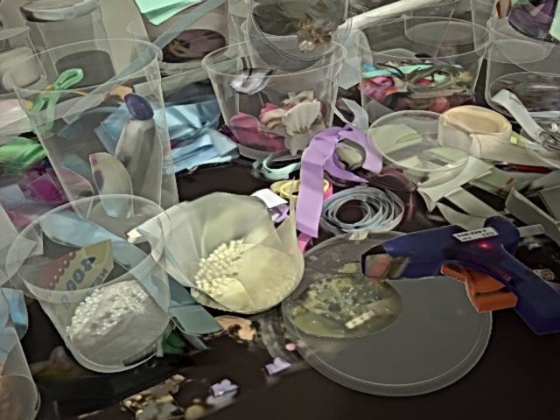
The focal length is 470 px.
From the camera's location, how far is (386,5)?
619 mm

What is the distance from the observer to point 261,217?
37.4cm

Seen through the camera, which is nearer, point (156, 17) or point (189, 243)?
point (189, 243)

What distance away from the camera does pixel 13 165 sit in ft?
1.53

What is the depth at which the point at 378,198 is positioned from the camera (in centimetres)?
43.4

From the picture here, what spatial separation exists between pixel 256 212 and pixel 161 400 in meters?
0.15

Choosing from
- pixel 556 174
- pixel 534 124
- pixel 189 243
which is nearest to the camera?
pixel 189 243

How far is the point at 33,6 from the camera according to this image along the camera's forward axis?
0.60 m

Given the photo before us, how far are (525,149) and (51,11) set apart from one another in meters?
0.56

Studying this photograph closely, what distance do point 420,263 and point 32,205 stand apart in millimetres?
347

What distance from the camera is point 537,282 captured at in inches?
12.20

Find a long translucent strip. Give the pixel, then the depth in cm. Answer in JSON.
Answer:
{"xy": [162, 41], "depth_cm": 37.3}

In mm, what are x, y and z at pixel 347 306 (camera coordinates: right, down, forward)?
(48, 68, 335)

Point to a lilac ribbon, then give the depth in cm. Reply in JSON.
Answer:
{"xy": [321, 143], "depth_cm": 46.8}

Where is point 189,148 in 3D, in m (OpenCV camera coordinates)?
(-0.095, -0.065, 0.500)

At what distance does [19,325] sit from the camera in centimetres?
30.2

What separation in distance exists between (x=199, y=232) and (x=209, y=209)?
0.02m

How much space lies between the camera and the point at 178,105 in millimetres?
518

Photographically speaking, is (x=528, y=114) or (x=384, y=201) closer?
(x=384, y=201)
